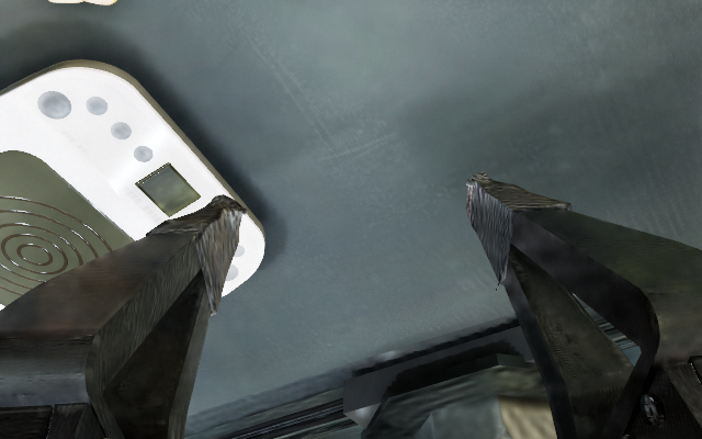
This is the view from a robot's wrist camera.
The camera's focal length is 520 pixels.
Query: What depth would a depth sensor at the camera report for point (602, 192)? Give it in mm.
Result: 301
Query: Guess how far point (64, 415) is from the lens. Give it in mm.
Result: 73
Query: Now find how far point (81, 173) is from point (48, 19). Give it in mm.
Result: 69
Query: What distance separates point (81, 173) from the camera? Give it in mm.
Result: 247
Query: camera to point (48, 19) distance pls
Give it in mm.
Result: 229
